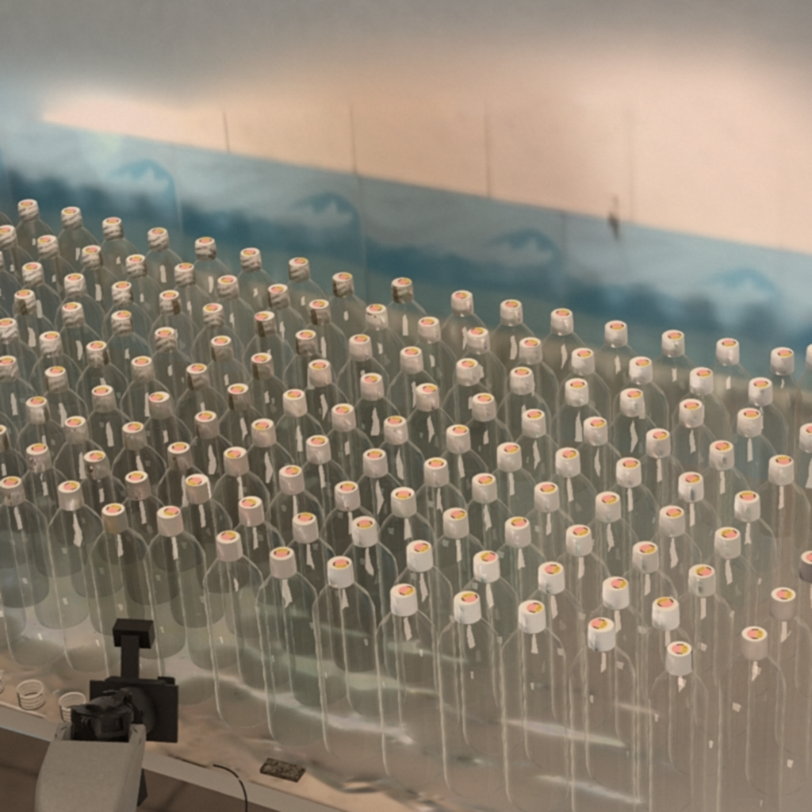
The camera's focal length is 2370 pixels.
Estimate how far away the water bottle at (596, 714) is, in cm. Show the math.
True size ≈ 6.9 cm
Opposite edges: (570, 714), (635, 714)
Size in pixels = 635 - 570 = 65 px
Distance = focal length × true size / size in pixels = 2370 × 6.9 / 65 = 251.6 cm
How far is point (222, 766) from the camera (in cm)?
272.8
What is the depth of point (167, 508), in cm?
272.7
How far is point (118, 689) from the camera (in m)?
2.658
